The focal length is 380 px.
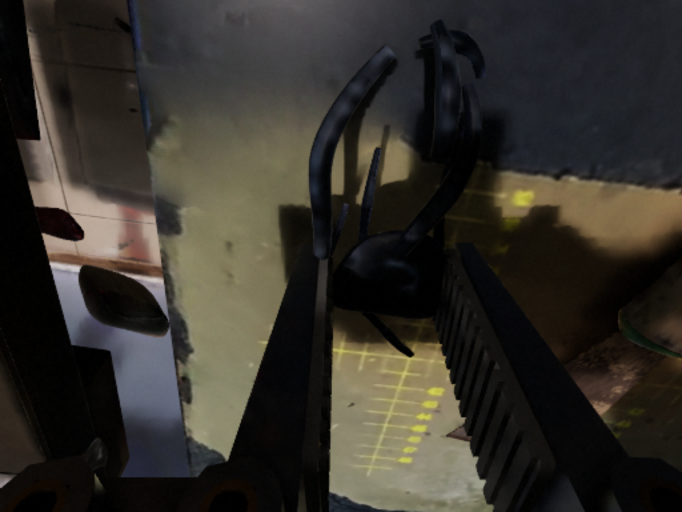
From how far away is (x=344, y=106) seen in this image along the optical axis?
2.79 inches

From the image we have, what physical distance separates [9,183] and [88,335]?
3.532ft

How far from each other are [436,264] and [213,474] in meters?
0.064

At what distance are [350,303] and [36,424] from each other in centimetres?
15.6

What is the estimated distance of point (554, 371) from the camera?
0.199 feet

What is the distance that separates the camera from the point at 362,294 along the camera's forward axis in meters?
0.095

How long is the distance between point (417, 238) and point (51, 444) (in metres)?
0.196

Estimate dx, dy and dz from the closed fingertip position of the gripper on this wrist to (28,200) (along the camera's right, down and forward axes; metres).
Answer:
(-0.121, -0.028, 0.036)

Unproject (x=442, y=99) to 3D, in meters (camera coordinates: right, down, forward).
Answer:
(0.018, -0.028, 0.068)

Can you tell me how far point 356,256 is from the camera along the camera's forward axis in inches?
3.56

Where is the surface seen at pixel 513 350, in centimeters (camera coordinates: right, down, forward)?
(2.9, 1.6, 6.4)

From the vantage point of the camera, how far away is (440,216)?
81 millimetres

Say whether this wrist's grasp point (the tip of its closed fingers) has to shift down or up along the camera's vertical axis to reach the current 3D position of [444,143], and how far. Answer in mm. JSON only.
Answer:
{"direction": "up", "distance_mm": 29}

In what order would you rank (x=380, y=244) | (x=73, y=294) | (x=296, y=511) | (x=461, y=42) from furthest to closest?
(x=73, y=294), (x=380, y=244), (x=461, y=42), (x=296, y=511)

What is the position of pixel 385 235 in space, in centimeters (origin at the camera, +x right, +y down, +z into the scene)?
(1.0, -0.5, 8.7)

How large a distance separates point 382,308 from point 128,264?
4.405 ft

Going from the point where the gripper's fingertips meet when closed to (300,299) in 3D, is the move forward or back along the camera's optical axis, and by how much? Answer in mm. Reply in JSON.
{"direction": "back", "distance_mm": 23}

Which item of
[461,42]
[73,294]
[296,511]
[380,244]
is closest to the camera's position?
[296,511]

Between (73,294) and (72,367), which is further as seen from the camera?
(73,294)

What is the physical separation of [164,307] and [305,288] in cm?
120.0

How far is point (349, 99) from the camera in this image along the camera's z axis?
71 mm

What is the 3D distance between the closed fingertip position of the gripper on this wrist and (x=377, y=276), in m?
0.007

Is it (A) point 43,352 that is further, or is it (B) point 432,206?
(A) point 43,352

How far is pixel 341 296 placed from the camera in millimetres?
96

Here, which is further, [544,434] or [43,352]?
[43,352]

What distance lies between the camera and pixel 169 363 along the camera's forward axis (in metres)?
0.985

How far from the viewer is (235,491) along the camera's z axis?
1.64 inches
